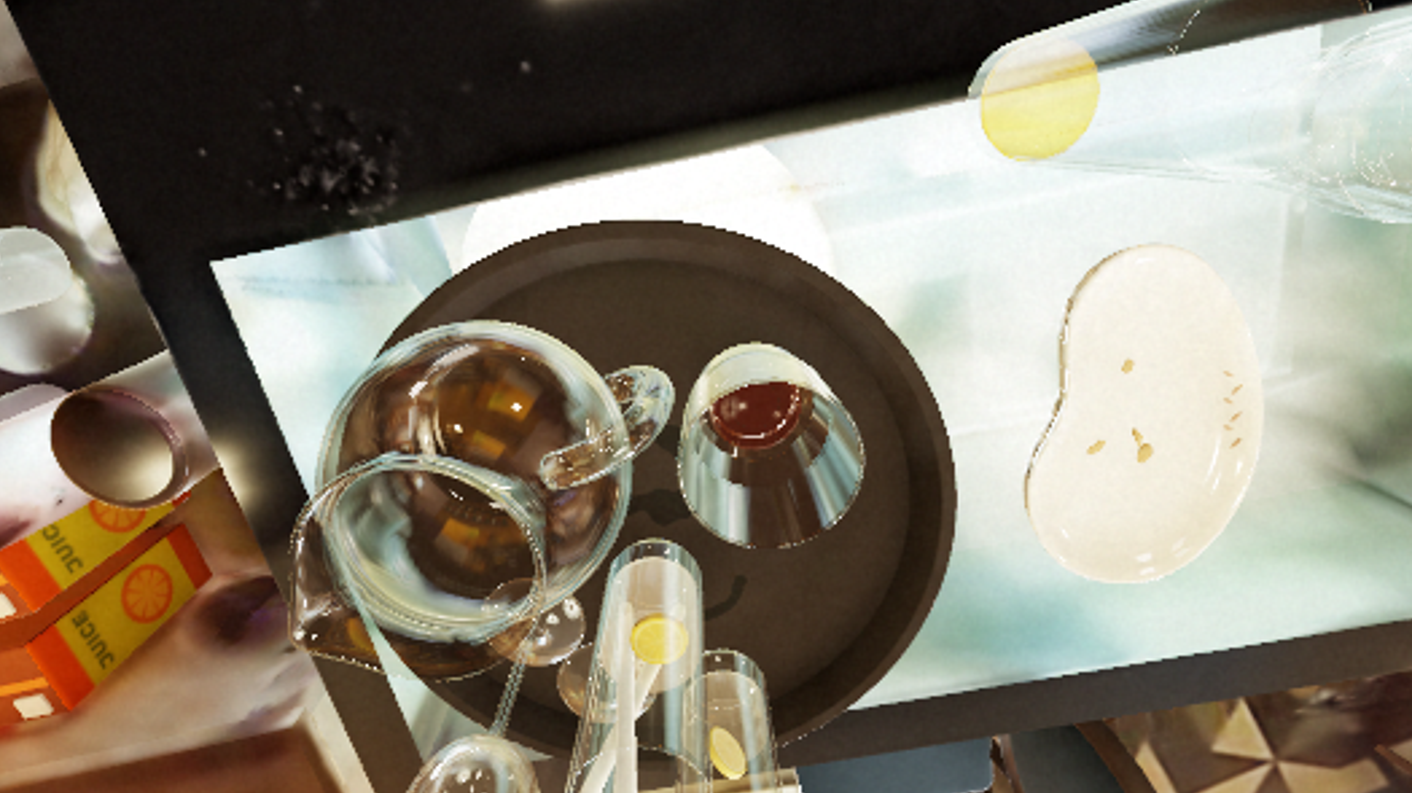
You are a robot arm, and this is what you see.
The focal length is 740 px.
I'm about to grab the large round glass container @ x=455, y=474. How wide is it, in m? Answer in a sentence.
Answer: From the image, the width of the large round glass container @ x=455, y=474 is estimated at 0.126 m.
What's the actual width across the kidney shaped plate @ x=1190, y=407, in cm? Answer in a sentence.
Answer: The real-world width of the kidney shaped plate @ x=1190, y=407 is close to 11.1 cm.
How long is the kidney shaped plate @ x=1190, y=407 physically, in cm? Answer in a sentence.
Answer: The overall length of the kidney shaped plate @ x=1190, y=407 works out to 18.9 cm.
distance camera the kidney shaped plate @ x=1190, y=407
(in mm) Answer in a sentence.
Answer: Seen from the camera, the kidney shaped plate @ x=1190, y=407 lies at a depth of 407 mm.
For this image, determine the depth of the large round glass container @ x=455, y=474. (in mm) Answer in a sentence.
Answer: The large round glass container @ x=455, y=474 is at a depth of 256 mm.
